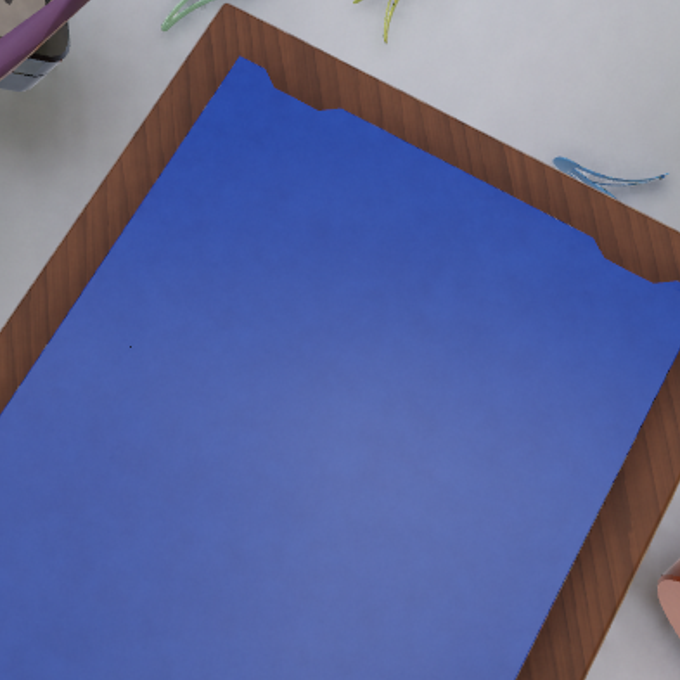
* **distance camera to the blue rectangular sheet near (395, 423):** 19.7 cm.
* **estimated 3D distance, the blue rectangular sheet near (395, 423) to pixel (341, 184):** 5.1 cm.
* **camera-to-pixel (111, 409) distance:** 20.0 cm.
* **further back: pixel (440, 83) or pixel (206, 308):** Pixel (440, 83).
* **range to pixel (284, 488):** 19.5 cm.
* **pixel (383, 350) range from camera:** 20.0 cm.
